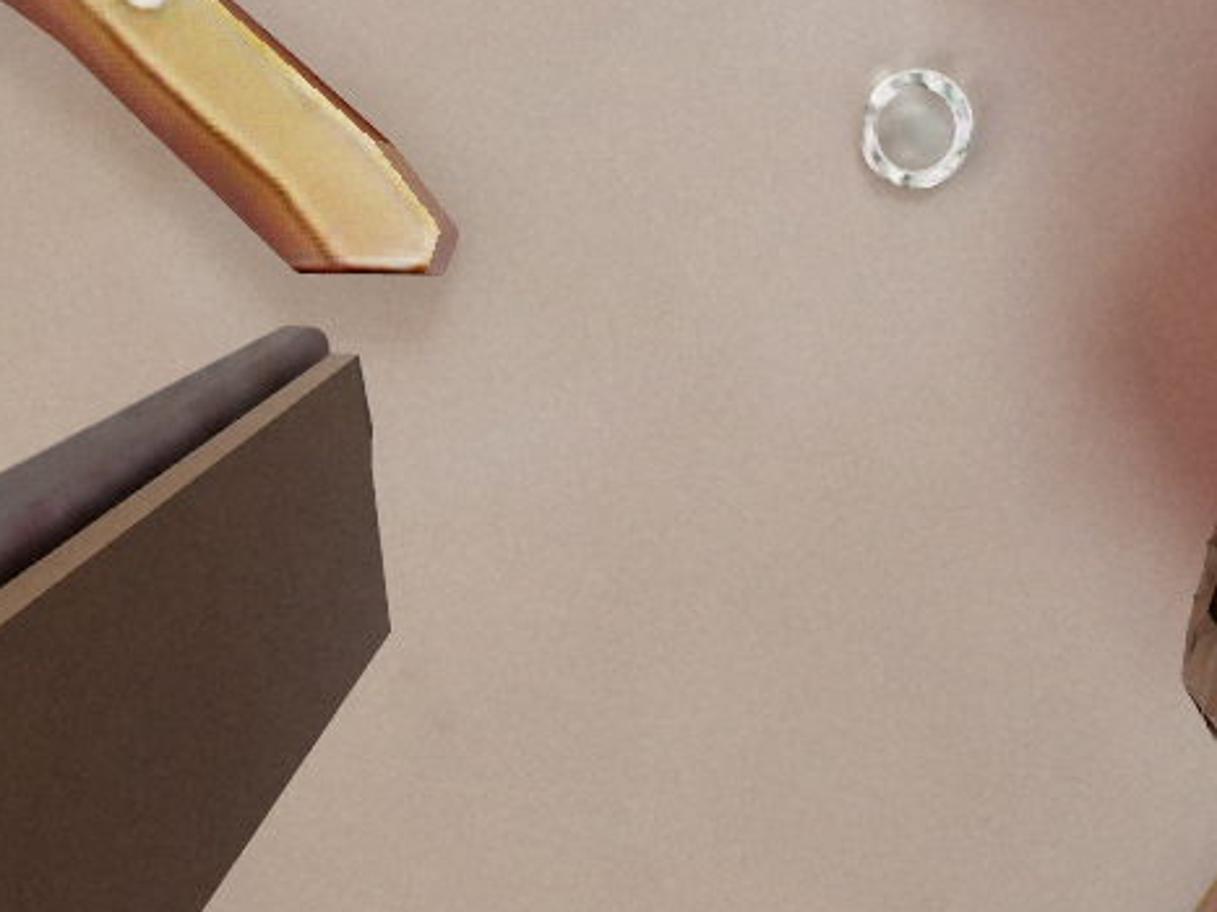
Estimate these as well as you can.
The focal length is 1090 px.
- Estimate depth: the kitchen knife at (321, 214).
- about 21.1 centimeters
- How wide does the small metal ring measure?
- about 2.2 centimeters
